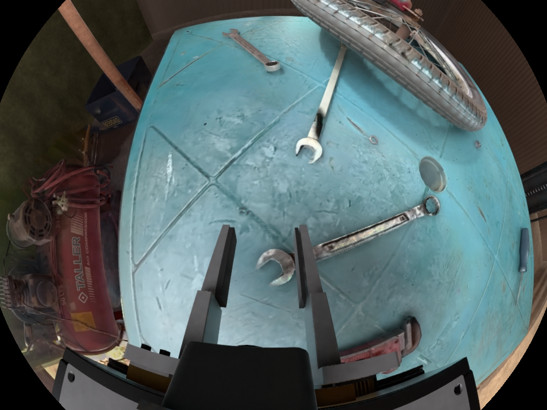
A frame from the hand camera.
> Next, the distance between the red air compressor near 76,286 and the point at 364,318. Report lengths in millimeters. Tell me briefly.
My estimate is 924 millimetres.
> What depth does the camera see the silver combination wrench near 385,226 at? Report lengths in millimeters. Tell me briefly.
Looks like 174 millimetres.
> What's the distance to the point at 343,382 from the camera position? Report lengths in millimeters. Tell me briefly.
Maybe 50 millimetres.
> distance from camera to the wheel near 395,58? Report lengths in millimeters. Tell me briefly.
Depth: 130 millimetres.
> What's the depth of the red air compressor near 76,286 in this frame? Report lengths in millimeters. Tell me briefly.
460 millimetres or so.
